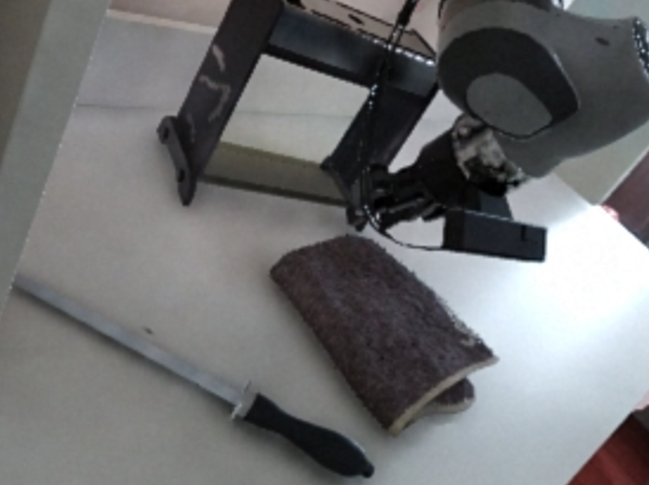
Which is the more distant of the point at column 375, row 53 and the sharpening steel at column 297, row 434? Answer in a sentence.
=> Between the sharpening steel at column 297, row 434 and the point at column 375, row 53, the one that lies farther from the camera is the point at column 375, row 53.
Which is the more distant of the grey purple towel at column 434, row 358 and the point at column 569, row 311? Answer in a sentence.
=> Between the point at column 569, row 311 and the grey purple towel at column 434, row 358, the one that lies farther from the camera is the point at column 569, row 311.
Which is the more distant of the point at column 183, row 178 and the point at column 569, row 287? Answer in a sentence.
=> Between the point at column 569, row 287 and the point at column 183, row 178, the one that lies farther from the camera is the point at column 569, row 287.
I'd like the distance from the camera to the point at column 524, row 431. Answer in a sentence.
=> The point at column 524, row 431 lies at roughly 628 mm from the camera.
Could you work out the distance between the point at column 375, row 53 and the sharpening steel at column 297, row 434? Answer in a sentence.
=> A straight line from the point at column 375, row 53 to the sharpening steel at column 297, row 434 would be 349 mm long.
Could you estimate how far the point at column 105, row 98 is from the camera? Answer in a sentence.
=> Along the camera's viewing axis, the point at column 105, row 98 is 689 mm out.
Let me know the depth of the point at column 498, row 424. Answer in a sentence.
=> The distance from the camera to the point at column 498, row 424 is 617 mm.
